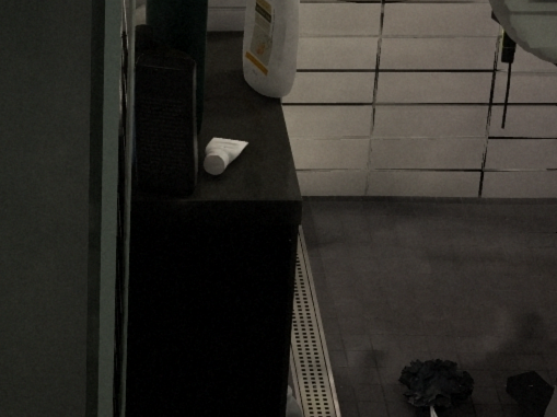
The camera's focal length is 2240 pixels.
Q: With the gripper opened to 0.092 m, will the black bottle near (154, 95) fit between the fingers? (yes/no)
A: yes
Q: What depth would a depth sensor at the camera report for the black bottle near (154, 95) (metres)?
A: 2.59 m
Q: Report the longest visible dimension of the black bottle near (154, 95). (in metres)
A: 0.15 m
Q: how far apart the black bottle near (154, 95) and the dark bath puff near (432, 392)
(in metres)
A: 1.39 m
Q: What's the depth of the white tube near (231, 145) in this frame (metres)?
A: 2.74 m
